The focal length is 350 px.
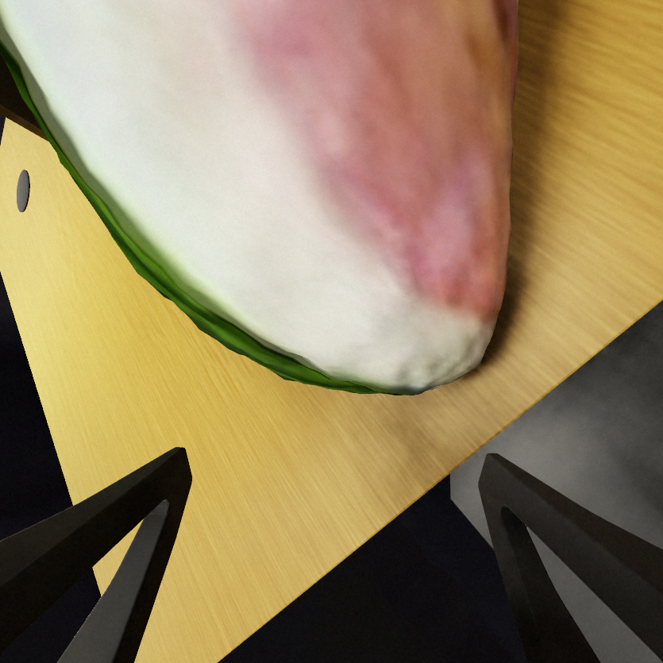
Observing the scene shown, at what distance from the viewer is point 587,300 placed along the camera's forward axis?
0.12 meters

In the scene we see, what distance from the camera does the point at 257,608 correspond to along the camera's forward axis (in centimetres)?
21.3

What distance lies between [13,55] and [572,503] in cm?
14.5

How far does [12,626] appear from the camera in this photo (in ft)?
0.16

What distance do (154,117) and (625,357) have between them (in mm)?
631

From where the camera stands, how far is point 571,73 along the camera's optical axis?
135mm

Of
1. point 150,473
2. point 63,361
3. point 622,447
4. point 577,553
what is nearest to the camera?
point 577,553

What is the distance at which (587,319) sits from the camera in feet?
0.41

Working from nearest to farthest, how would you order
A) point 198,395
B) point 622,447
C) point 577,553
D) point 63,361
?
point 577,553 → point 198,395 → point 63,361 → point 622,447

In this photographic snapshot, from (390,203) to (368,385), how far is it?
54 mm

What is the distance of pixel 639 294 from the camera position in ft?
0.38

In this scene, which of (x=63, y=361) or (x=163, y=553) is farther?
(x=63, y=361)

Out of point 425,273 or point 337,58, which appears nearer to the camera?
point 337,58

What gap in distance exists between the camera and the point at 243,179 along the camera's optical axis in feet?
0.22

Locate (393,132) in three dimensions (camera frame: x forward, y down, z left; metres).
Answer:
(0.075, -0.040, -0.013)

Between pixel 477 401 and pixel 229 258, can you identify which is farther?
pixel 477 401

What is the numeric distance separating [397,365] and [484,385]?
0.07 metres

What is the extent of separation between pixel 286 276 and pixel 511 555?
0.294ft

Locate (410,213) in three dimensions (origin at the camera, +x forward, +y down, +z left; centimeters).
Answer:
(8.1, -2.6, -1.8)

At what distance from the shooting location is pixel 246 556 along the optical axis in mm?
222

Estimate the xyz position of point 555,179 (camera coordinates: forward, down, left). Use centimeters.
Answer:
(13.5, -5.6, -8.4)

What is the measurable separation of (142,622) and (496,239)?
0.14 meters

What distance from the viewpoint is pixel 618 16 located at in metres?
0.13
